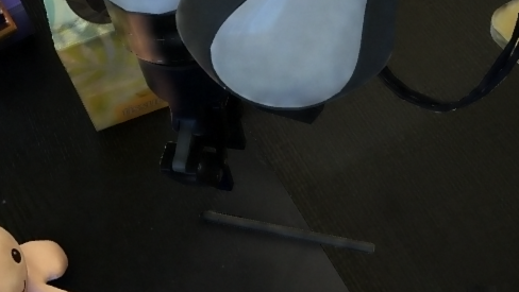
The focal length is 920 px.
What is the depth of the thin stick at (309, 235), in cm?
78.6
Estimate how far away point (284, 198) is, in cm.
81.2
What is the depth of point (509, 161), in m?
1.593
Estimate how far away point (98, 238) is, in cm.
82.8
